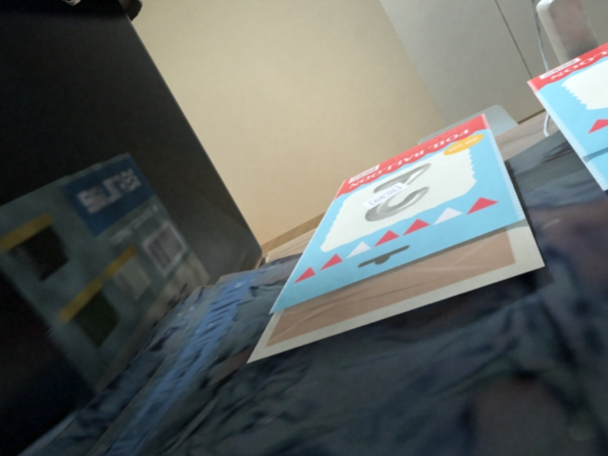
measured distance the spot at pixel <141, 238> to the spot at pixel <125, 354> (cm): 10.9
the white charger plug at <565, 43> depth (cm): 40.1
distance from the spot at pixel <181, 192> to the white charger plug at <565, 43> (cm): 37.7
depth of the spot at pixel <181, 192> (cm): 50.4
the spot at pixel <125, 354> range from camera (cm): 33.9
